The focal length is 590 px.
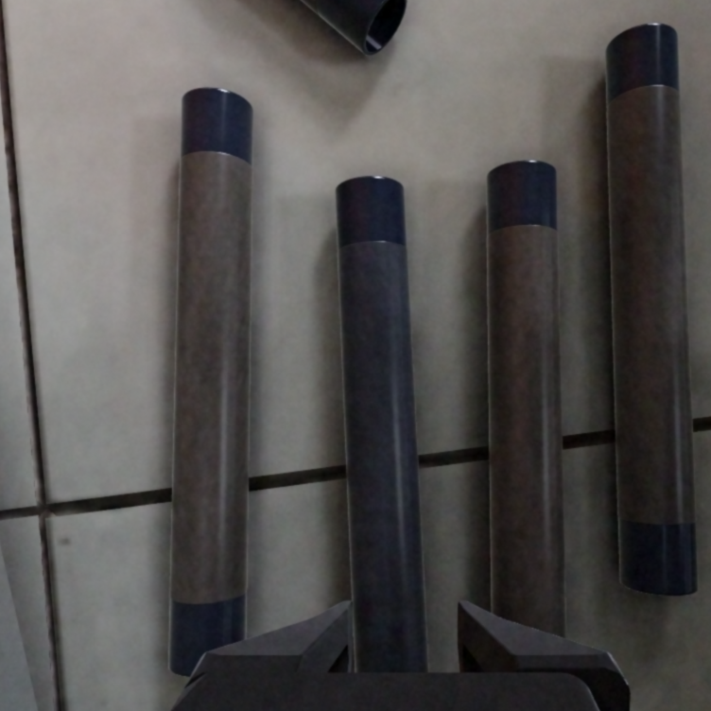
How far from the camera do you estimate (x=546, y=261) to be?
0.619ft

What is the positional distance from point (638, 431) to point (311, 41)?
0.602 ft

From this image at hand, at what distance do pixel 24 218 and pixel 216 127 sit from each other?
0.08 m

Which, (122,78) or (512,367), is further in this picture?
(122,78)

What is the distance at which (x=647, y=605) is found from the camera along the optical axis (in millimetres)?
196

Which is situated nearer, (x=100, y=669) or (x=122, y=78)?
(x=100, y=669)

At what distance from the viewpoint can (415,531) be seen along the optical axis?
0.608ft

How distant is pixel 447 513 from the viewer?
20.4 centimetres

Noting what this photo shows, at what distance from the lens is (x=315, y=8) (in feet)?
0.70

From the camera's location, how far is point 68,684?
8.17 inches

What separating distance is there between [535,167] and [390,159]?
0.180ft

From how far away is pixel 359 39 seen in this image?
0.687 feet

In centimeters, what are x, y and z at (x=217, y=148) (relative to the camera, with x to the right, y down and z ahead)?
(-4.4, -6.7, 19.9)

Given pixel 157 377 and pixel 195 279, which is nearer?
pixel 195 279

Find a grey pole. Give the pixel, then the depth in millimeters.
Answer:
(515,288), 188 millimeters

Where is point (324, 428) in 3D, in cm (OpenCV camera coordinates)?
(-1.0, 2.6, 21.1)

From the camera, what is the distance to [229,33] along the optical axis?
0.23 m

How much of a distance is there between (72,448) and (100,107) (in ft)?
0.41
